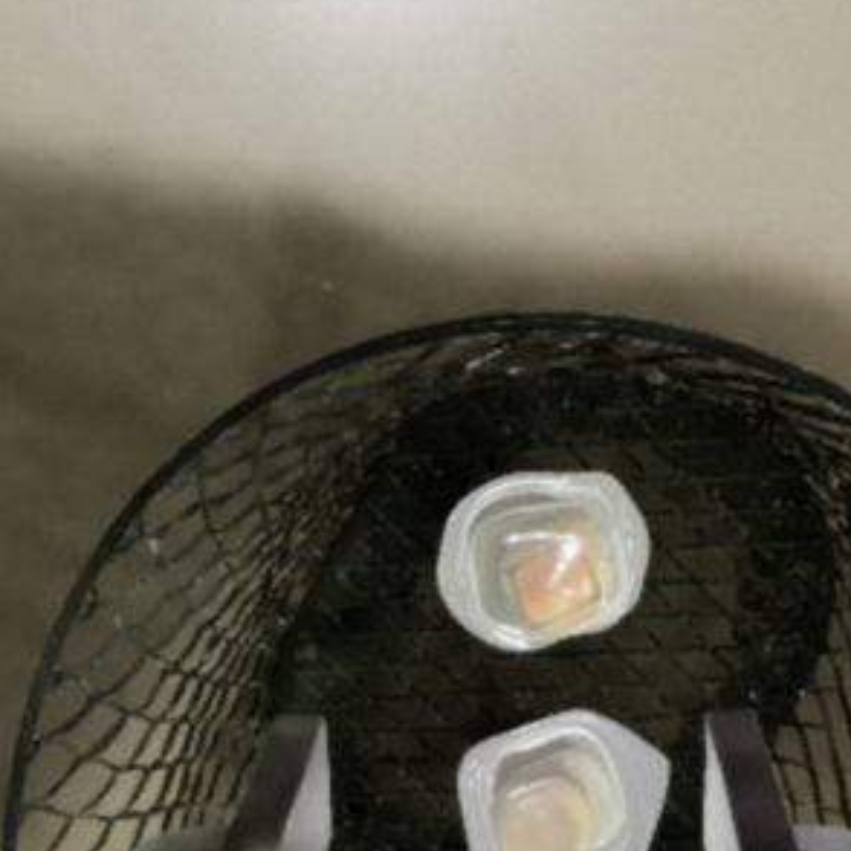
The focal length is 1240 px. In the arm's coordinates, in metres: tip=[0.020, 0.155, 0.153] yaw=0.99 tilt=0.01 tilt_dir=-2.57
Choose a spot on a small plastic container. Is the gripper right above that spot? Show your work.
Small plastic container: pixel (562, 536)
Going straight down, the gripper lands at: (531, 583)
Gap right in the picture: about 0.007 m
Gap up in the picture: about 0.009 m
Picture right, in the arm's axes = (cos(yaw), sin(yaw)) = (cos(0.99), sin(0.99)) = (0.549, 0.836)
Picture up, in the arm's axes = (-sin(yaw), cos(yaw)) = (-0.836, 0.549)
Move = gap right * picture right + gap up * picture up = 0.007 * (0.549, 0.836) + 0.009 * (-0.836, 0.549) = (-0.004, 0.011) m
Goal = tip + move = (0.020, 0.155) + (-0.004, 0.011) = (0.016, 0.166) m
Length of the move = sqrt((-0.004)^2 + 0.011^2) = 0.012 m
Lined up (within 0.02 m)? 0.012 < 0.02, so yes
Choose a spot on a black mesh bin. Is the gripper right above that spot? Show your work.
Black mesh bin: pixel (348, 635)
Going straight down, the gripper lands at: (531, 583)
Gap right in the picture: about -0.044 m
Gap up in the picture: about -0.025 m
Picture right, in the arm's axes = (cos(yaw), sin(yaw)) = (cos(0.99), sin(0.99)) = (0.549, 0.836)
Picture up, in the arm's axes = (-sin(yaw), cos(yaw)) = (-0.836, 0.549)
Move = gap right * picture right + gap up * picture up = -0.044 * (0.549, 0.836) + (-0.025) * (-0.836, 0.549) = (-0.003, -0.051) m
Goal = tip + move = (0.020, 0.155) + (-0.003, -0.051) = (0.017, 0.104) m
Length of the move = sqrt((-0.003)^2 + (-0.051)^2) = 0.051 m
Lined up (within 0.02 m)? 0.051 >= 0.02, so no
